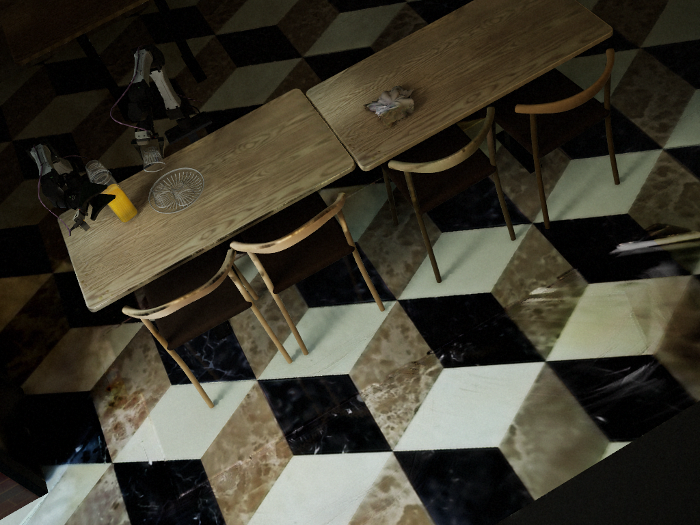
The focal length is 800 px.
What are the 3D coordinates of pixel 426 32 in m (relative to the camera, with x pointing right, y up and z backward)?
(0.343, 1.025, -3.586)

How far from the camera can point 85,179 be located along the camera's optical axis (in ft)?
11.546

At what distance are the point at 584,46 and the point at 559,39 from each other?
11.1 centimetres

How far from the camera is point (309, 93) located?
11.616 ft

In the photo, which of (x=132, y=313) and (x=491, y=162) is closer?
(x=132, y=313)

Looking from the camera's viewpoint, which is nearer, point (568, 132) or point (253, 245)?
point (253, 245)

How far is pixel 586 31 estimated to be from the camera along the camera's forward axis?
3.340 meters

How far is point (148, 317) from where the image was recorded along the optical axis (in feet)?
9.985

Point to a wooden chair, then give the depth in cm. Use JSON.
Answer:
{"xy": [200, 305], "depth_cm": 332.7}

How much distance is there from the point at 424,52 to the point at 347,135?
546 millimetres

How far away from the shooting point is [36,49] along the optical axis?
14.068ft

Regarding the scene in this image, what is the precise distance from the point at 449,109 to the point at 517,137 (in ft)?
1.279

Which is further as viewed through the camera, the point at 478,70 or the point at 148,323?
the point at 478,70

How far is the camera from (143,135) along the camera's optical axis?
3.055 metres

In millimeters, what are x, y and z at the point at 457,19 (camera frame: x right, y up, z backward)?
(480, 1083, -3586)

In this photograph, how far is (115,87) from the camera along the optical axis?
4.942 m

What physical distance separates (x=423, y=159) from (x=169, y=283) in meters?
1.219

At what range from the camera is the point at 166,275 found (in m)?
3.472

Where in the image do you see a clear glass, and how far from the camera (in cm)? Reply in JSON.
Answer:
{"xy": [154, 160], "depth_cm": 318.4}
